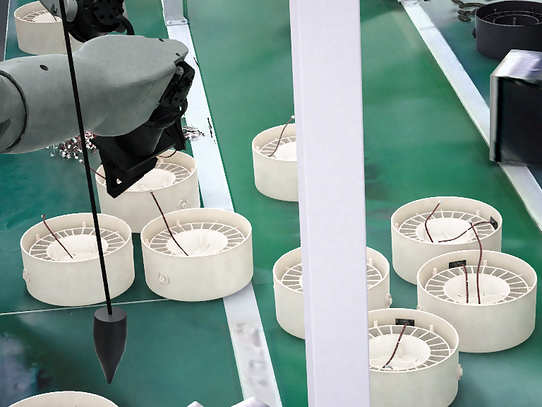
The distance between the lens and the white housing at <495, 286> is 189cm.
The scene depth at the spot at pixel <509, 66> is 227cm.
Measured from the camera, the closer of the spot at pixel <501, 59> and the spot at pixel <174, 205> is the spot at pixel <174, 205>.
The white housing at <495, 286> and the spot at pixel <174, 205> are 48cm apart.
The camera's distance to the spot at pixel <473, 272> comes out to 192cm.
